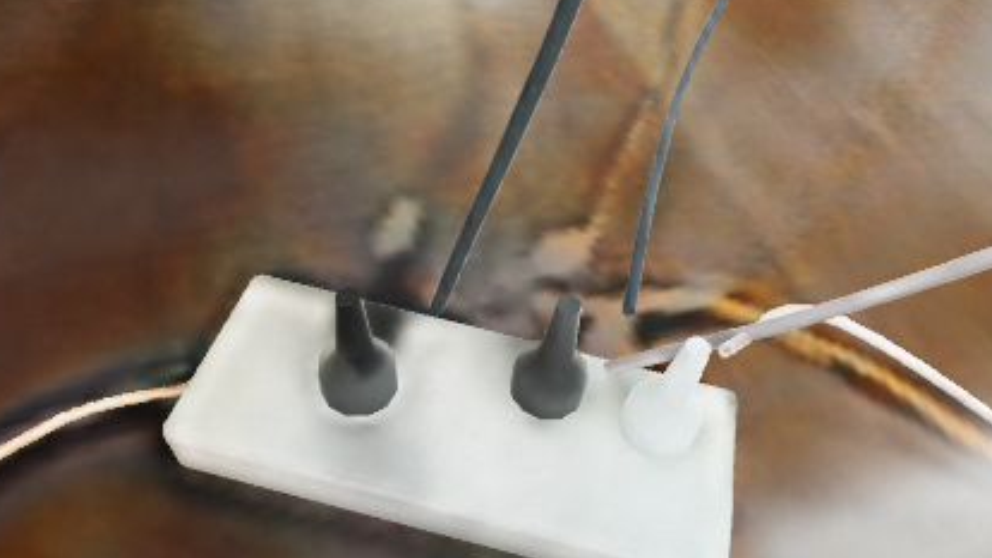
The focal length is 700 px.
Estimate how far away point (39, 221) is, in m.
0.40
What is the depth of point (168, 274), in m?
0.39
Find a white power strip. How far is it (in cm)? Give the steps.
Location: (640, 456)
Endpoints: (215, 338), (732, 475)
Size in the image = √((732 − 215)² + (475 − 338)²) = 535 px
Physical size ≈ 24.3 cm
Depth = focal length × physical size ÷ size in the image = 700 × 24.3 ÷ 535 = 31.8 cm
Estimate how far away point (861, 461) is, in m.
0.36
